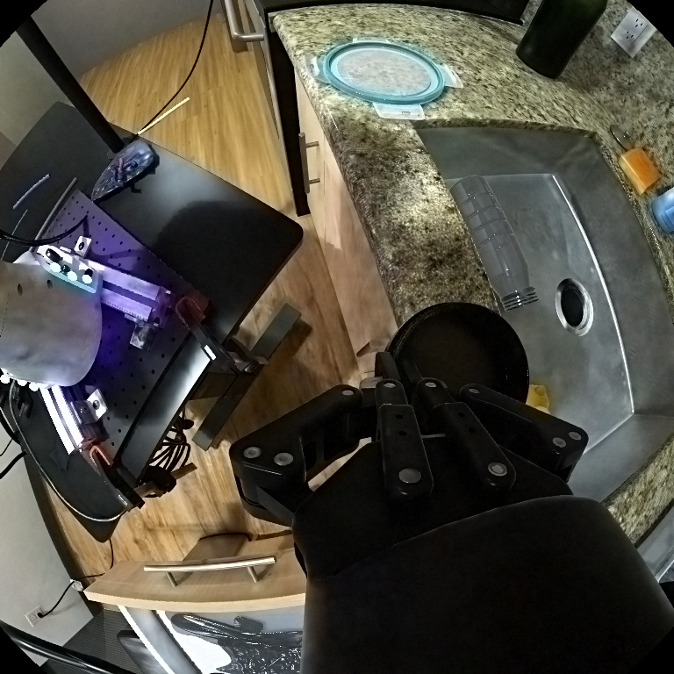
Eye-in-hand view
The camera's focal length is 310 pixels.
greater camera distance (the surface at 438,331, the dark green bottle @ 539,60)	The dark green bottle @ 539,60.
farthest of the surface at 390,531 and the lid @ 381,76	The lid @ 381,76.
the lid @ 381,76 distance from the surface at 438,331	0.345 meters.
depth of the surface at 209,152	1.213 meters.
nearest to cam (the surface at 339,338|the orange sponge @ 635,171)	The orange sponge @ 635,171.
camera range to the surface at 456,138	0.333 meters.
